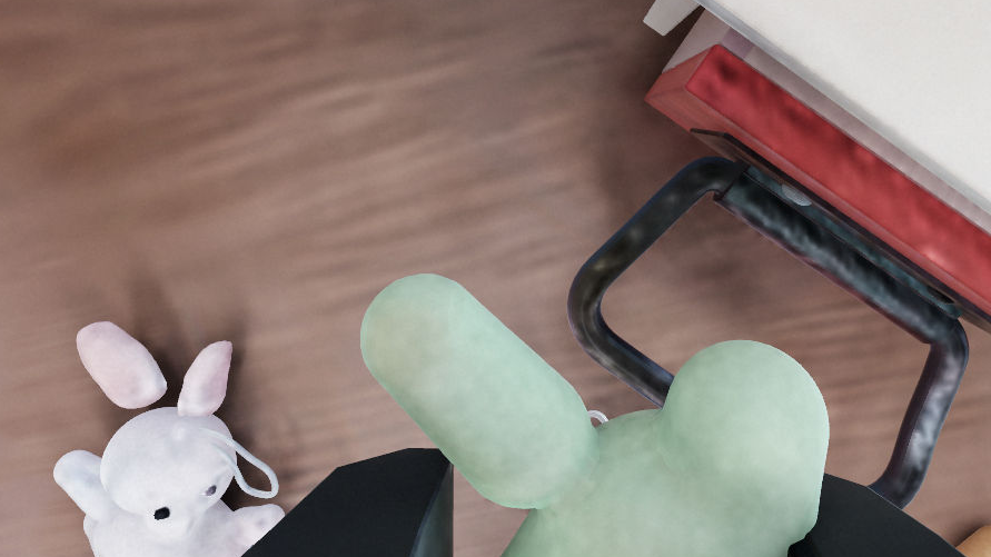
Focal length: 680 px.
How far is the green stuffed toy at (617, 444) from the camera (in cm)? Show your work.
Real size ≈ 3.3 cm
Edge pixels: (436, 444), (827, 444)
Apparent size = 827 − 436 = 391 px
Distance = focal length × real size ÷ apparent size = 680 × 3.3 ÷ 391 = 5.7 cm
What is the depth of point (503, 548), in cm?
21.8
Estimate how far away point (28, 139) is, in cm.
20.8
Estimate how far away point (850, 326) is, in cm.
20.7
